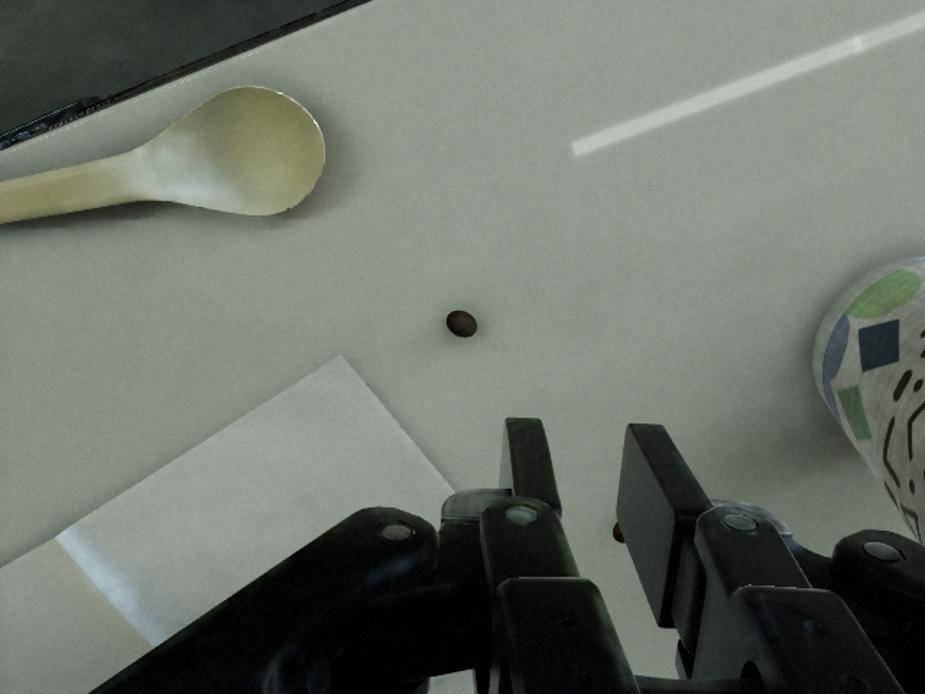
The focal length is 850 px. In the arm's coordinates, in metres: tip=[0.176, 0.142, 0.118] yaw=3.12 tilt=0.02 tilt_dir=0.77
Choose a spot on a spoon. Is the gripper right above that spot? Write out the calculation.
Spoon: pixel (233, 140)
Spot straight below the gripper: (539, 318)
Gap right in the image ≈ -0.093 m
Gap up in the image ≈ 0.047 m
Image right, in the arm's axes = (cos(yaw), sin(yaw)) = (cos(3.12), sin(3.12)) = (-1.000, 0.022)
Image up, in the arm's axes = (-sin(yaw), cos(yaw)) = (-0.022, -1.000)
Move = gap right * image right + gap up * image up = -0.093 * (-1.000, 0.022) + 0.047 * (-0.022, -1.000) = (0.092, -0.049) m
Target = tip + move = (0.176, 0.142) + (0.092, -0.049) = (0.268, 0.093) m
Length of the move = sqrt(0.092^2 + (-0.049)^2) = 0.104 m
Lined up (within 0.02 m)? 0.104 >= 0.02, so no
